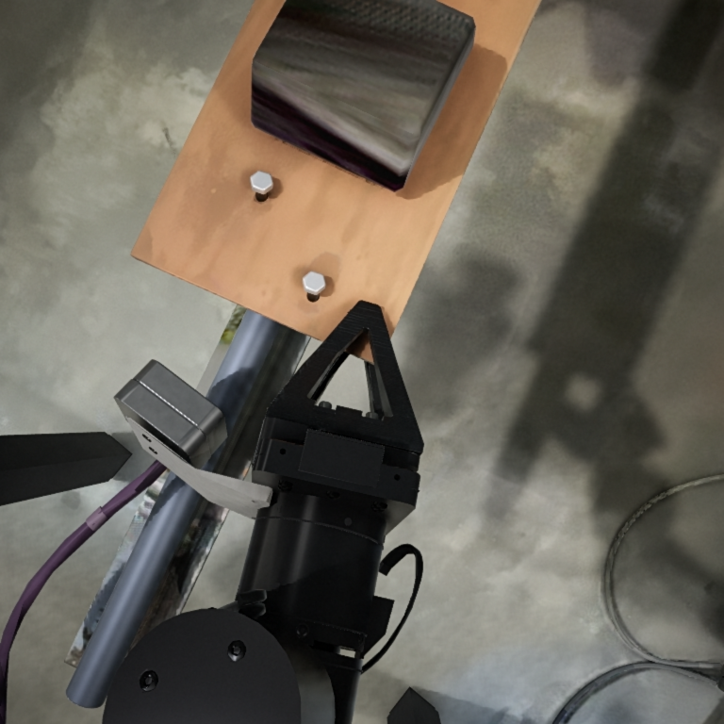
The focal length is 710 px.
Input: Estimate the distance between the camera and the thin curved cable @ (660, 660). [centimetres]
Output: 109.4 cm
Input: For this photo, is the spot at pixel (692, 673) or the spot at pixel (304, 96) closer to the camera?
Output: The spot at pixel (304, 96)
Input: What's the depth of the dark block @ (369, 76) in this frame (centimetres)?
Output: 30.5 cm
Input: does the spot at pixel (301, 723) exceed 32 cm in distance from the camera
True or false?
Output: False
Input: depth check: the spot at pixel (151, 229) beyond the spot at pixel (321, 556)? True or false?
Output: True
Input: How far does the camera sit from the spot at pixel (352, 518) (centimetres)?
Output: 29.0 cm
Input: what depth is the spot at pixel (281, 301) at
[centimetres]
Output: 34.9 cm
